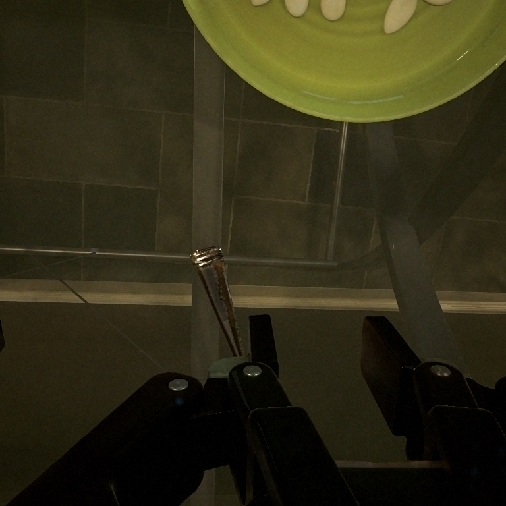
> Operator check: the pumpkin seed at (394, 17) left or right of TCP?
Hmm, right.
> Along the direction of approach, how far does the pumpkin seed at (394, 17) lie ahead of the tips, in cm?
About 10 centimeters.
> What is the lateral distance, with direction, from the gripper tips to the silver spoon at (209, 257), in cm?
Should be 4 centimeters left.
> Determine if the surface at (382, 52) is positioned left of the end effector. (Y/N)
N
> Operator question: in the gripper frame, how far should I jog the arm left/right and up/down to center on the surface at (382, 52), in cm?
Shift 5 centimeters right and 10 centimeters up.
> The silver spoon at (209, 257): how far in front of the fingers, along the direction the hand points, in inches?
About 4 inches, forward only.
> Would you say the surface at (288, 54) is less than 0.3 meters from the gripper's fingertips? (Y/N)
Y
